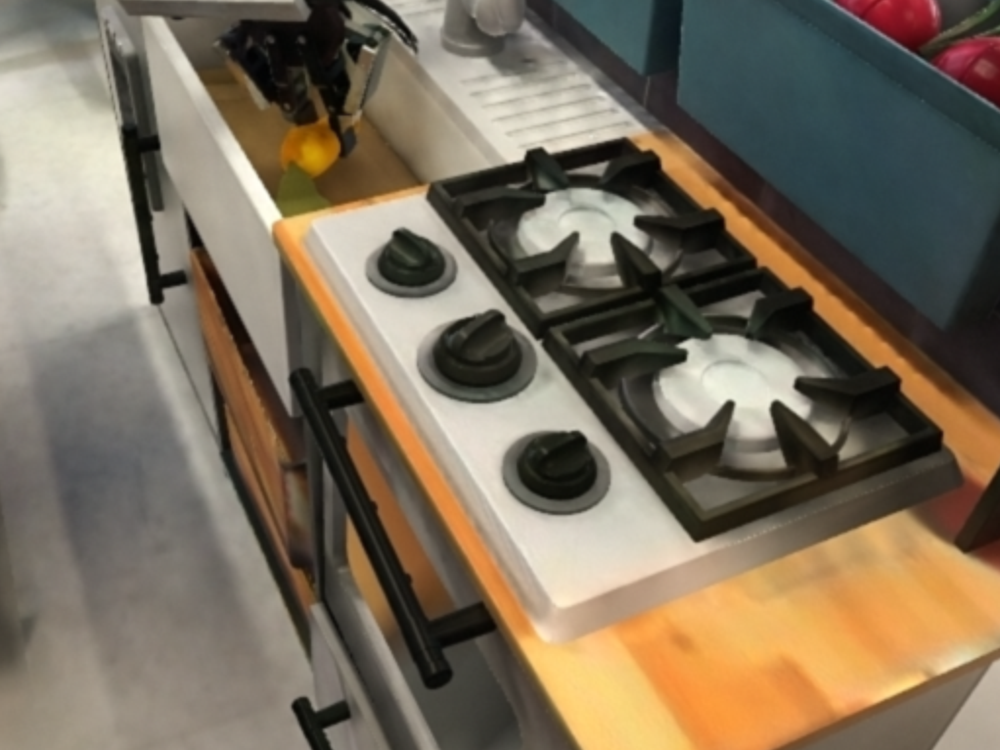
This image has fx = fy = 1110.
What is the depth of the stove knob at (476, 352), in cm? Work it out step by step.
Physical span ≈ 4.1 cm
Edge pixels: (440, 371), (514, 334)
Span in pixels = √((514 - 440)² + (371 - 334)²) = 83 px
Distance = focal length · physical span / span in pixels = 1110 · 4.1 / 83 = 54.8 cm
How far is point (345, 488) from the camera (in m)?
0.584
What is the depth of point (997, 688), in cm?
109.8
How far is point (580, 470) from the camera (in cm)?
48.3
